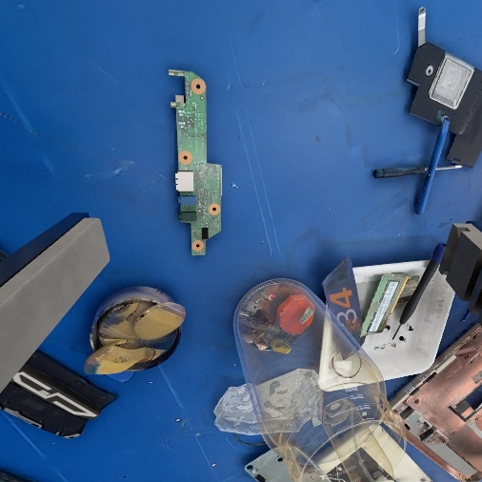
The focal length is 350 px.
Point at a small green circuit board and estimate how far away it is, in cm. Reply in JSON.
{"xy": [191, 149], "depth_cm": 21.8}
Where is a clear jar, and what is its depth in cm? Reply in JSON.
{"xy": [289, 365], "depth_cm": 19.0}
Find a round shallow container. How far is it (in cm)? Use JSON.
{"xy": [130, 342], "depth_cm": 24.1}
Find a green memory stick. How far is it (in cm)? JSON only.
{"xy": [375, 317], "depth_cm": 31.7}
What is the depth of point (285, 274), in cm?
28.2
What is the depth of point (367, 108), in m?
0.244
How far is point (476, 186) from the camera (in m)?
0.301
